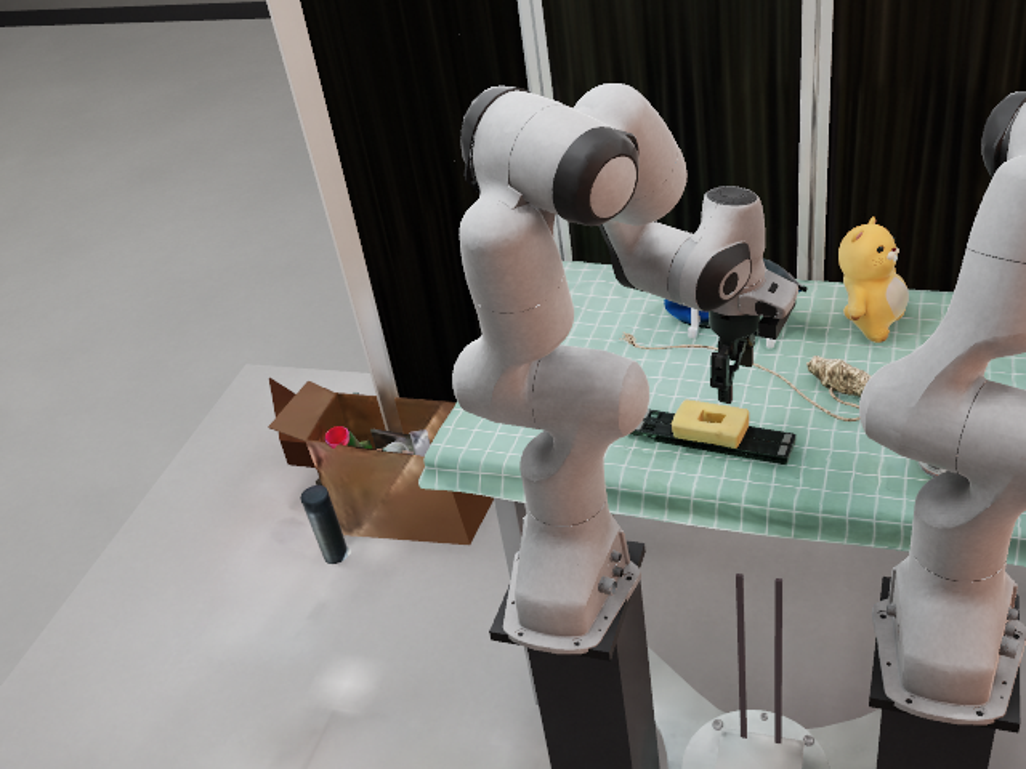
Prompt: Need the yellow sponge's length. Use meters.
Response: 0.12

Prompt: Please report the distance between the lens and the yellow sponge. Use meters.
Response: 1.82

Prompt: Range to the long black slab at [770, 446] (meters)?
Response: 1.78

